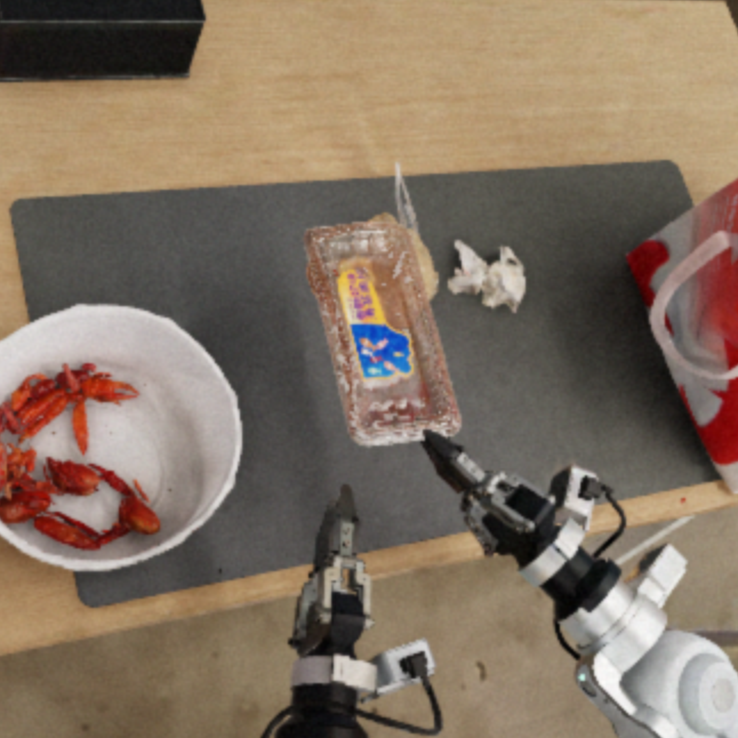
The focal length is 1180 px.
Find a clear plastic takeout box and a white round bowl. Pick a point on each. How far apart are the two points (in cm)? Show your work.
Clear plastic takeout box: at (403, 380), depth ≈ 100.9 cm
White round bowl: at (202, 428), depth ≈ 107.9 cm
Gap in the image plane ≈ 18.9 cm
Depth gap = 107.9 - 100.9 = 7.0 cm
Straight-line distance = sqrt(gap in the image plane^2 + depth gap^2) = sqrt(18.9^2 + 7.0^2) = 20.2 cm
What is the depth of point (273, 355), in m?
1.169
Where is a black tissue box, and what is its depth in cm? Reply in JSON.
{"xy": [87, 23], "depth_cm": 114.2}
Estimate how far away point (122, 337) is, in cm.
106.3
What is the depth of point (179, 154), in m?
1.228
